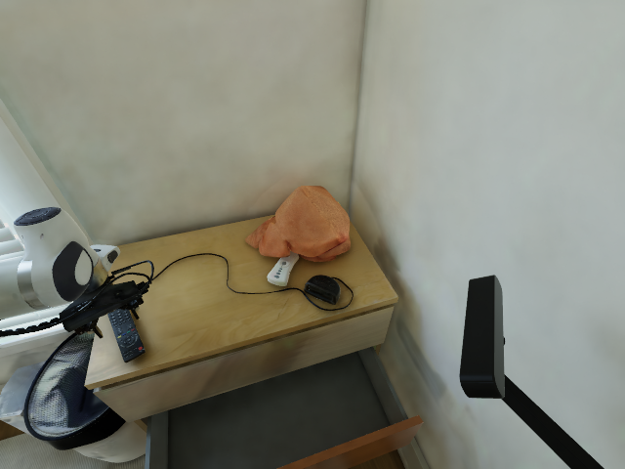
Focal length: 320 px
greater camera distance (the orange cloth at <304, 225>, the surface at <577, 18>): orange cloth at <304, 225>
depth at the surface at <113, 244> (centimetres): 109.7
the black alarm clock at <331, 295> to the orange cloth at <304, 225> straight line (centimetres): 21.6
